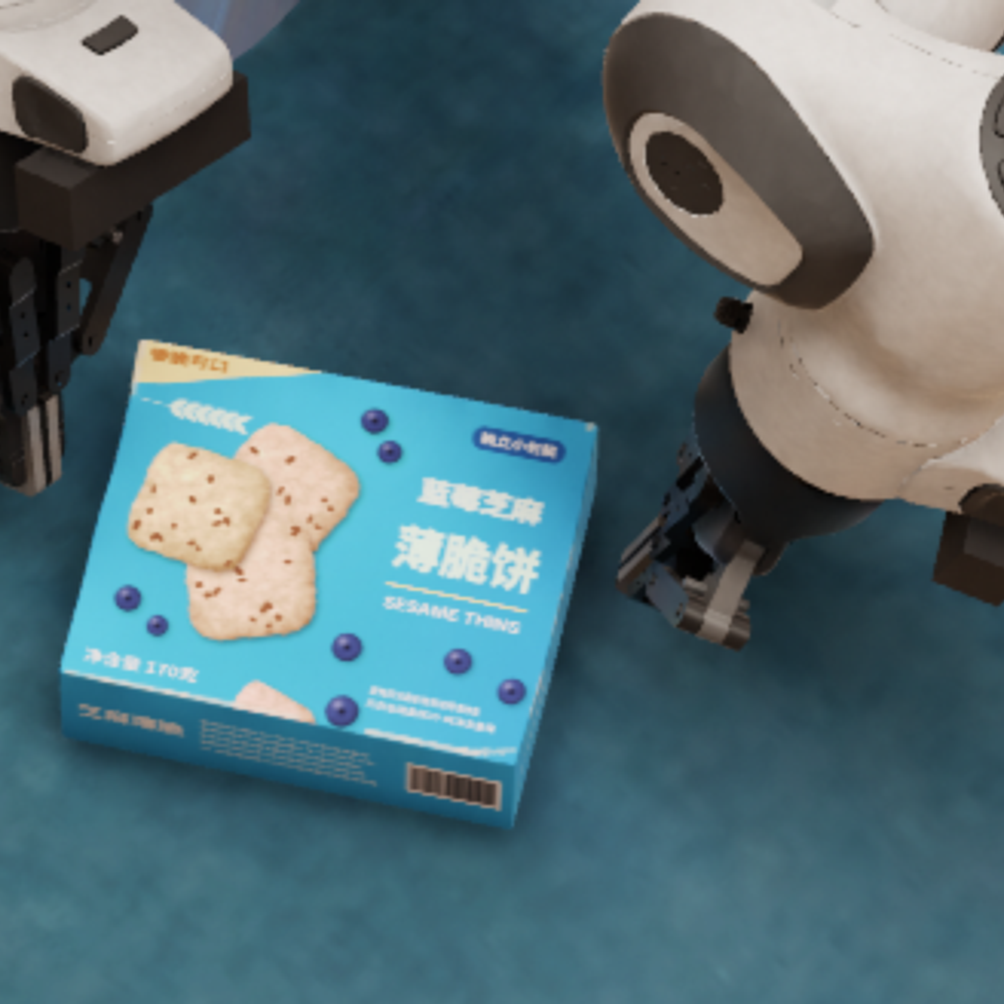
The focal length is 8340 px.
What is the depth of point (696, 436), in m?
2.811
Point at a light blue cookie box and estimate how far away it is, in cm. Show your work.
Pixel: (408, 632)
Edges: (94, 532), (562, 629)
Apparent span = sqrt((562 - 94)**2 + (629 - 532)**2) = 478 px
True span ~ 16.9 cm
Depth = focal length * true span / apparent span = 8340 * 16.9 / 478 = 294.9 cm
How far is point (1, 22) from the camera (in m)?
2.799
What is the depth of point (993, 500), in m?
2.776
